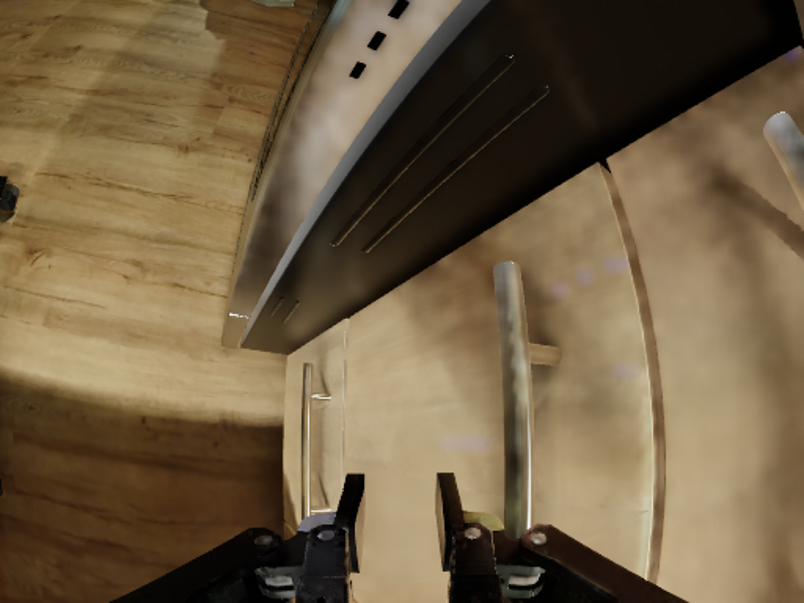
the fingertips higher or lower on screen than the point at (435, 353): lower
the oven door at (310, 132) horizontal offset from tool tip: left by 1.7 in
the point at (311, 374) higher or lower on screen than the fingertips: higher
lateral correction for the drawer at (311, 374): left
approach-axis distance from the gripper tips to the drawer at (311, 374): 9.9 in
